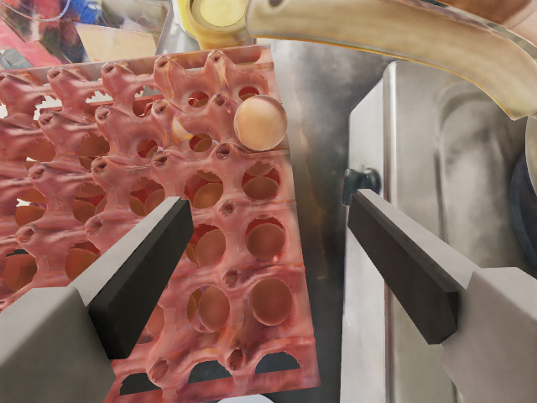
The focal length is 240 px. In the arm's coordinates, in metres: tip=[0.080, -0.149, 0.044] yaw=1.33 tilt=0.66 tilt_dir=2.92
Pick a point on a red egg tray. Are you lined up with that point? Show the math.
Red egg tray: at (288, 265)
Spot straight below the gripper: (271, 244)
Error right in the image ≈ 0.013 m
Error up in the image ≈ -0.018 m
Image right, in the arm's axes = (cos(yaw), sin(yaw)) = (cos(1.33), sin(1.33)) = (0.238, 0.971)
Image up, in the arm's axes = (-sin(yaw), cos(yaw)) = (-0.971, 0.238)
Move = error right × image right + error up × image up = 0.013 × (0.238, 0.971) + (-0.018) × (-0.971, 0.238) = (0.021, 0.008) m
Goal = tip + move = (0.080, -0.149) + (0.021, 0.008) = (0.101, -0.141) m
Length of the move = √(0.021² + 0.008²) = 0.022 m
Lined up (within 0.02 m)? 0.022 ≥ 0.02, so no
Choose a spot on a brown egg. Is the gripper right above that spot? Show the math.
Brown egg: at (257, 127)
Spot straight below the gripper: (271, 244)
Error right in the image ≈ -0.007 m
Error up in the image ≈ 0.080 m
Image right, in the arm's axes = (cos(yaw), sin(yaw)) = (cos(1.33), sin(1.33)) = (0.238, 0.971)
Image up, in the arm's axes = (-sin(yaw), cos(yaw)) = (-0.971, 0.238)
Move = error right × image right + error up × image up = -0.007 × (0.238, 0.971) + 0.080 × (-0.971, 0.238) = (-0.079, 0.012) m
Goal = tip + move = (0.080, -0.149) + (-0.079, 0.012) = (0.001, -0.137) m
Length of the move = √((-0.079)² + 0.012²) = 0.080 m
Lined up (within 0.02 m)? 0.080 ≥ 0.02, so no
